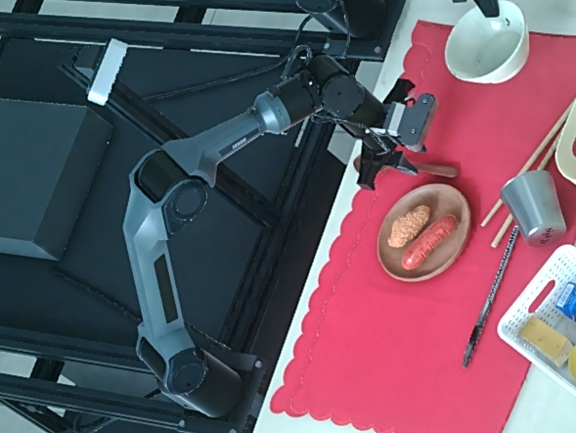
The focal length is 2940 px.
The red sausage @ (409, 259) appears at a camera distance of 403 cm.
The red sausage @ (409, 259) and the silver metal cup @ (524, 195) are 20 cm apart.
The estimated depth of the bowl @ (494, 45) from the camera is 408 cm.
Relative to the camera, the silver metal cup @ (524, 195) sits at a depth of 392 cm.
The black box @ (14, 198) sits 450 cm from the camera.
